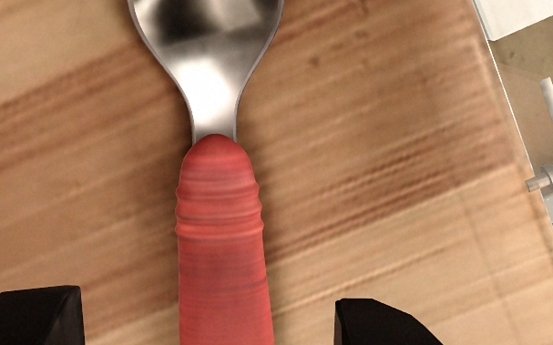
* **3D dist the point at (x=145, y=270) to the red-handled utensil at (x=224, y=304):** 26 millimeters
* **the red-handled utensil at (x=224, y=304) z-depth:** 137 millimeters
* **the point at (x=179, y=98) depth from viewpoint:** 143 millimeters
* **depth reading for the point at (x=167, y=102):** 143 millimeters
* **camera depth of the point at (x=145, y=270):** 153 millimeters
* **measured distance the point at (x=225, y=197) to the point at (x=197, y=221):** 8 millimeters
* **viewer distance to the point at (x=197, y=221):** 135 millimeters
